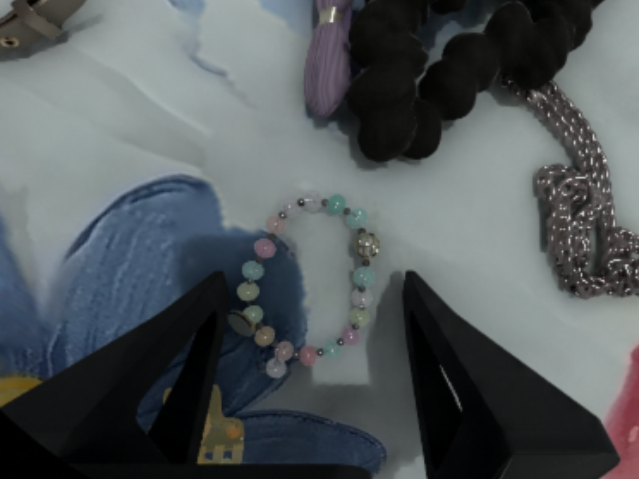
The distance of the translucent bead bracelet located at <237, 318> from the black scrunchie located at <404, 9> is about 117 mm.
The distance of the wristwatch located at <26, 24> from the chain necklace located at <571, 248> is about 207 mm.
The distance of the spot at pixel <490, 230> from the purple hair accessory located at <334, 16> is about 97 mm.
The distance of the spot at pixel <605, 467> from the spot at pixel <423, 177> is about 102 mm.
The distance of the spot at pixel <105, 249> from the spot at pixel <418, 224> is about 120 mm.
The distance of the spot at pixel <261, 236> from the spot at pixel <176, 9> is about 87 mm.
